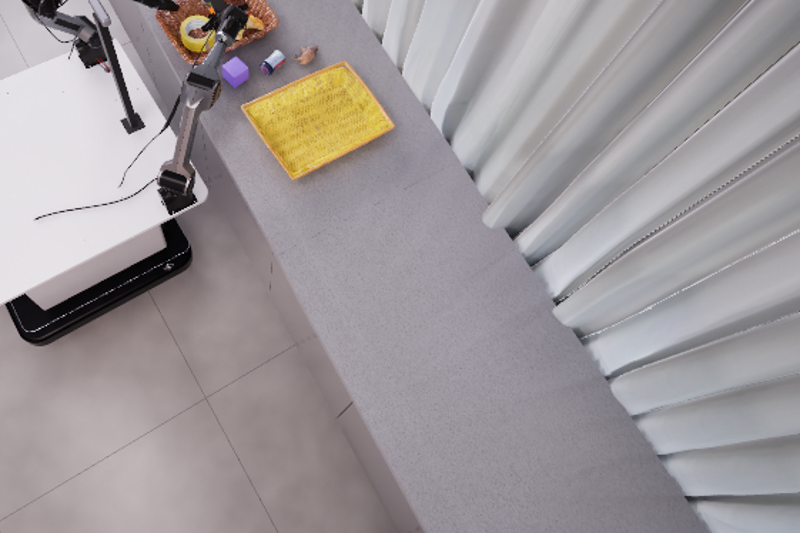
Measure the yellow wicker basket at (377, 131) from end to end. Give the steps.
Physical span ≈ 38.4 cm
Endpoints: (265, 144), (370, 90)
Span in pixels = √((370 − 265)² + (144 − 90)²) = 118 px
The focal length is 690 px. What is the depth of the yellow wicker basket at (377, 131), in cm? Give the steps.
Distance = focal length × physical span / span in pixels = 690 × 38.4 / 118 = 224.5 cm
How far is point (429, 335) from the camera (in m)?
1.96
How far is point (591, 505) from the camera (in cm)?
183.1
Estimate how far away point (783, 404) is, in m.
1.39
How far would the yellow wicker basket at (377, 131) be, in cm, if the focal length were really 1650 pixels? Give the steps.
Distance = focal length × physical span / span in pixels = 1650 × 38.4 / 118 = 536.9 cm
